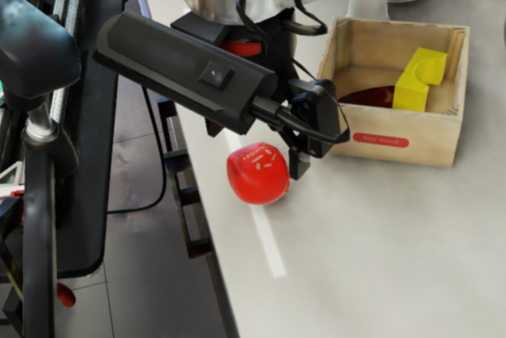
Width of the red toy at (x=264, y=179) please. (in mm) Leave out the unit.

56

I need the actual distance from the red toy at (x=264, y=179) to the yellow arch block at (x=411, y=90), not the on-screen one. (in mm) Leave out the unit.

170

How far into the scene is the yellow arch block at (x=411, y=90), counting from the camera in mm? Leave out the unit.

635

